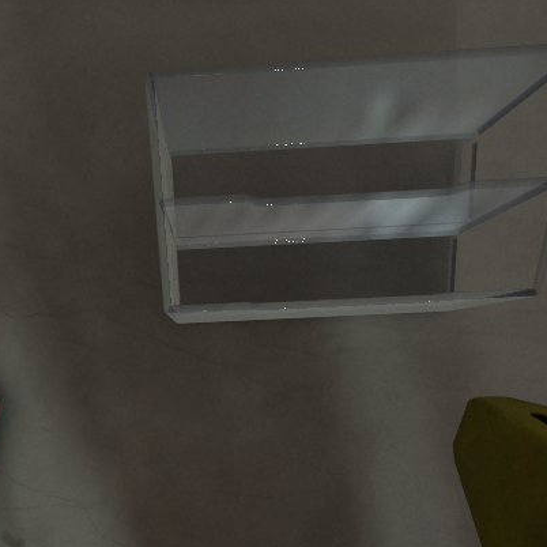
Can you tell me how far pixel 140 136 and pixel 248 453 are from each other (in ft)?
0.425

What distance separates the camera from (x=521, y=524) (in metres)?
0.084

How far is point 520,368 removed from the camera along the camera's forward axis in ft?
0.762

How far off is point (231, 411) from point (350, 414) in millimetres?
46

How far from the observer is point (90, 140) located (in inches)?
7.64

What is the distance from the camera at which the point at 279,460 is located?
0.748ft

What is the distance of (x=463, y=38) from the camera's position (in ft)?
0.672

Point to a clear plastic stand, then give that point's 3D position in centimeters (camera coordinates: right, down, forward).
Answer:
(274, 227), at (-0.1, -1.4, 17.7)

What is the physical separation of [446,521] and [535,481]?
7.13 inches

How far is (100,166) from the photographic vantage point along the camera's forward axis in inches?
7.72

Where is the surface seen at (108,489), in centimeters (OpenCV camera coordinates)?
(-6.9, 8.9, 22.1)

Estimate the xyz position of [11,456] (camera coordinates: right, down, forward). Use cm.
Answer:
(-10.7, 7.5, 21.3)

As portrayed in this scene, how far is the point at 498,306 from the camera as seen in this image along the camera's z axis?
8.90 inches

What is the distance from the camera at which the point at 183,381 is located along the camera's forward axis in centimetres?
21.6
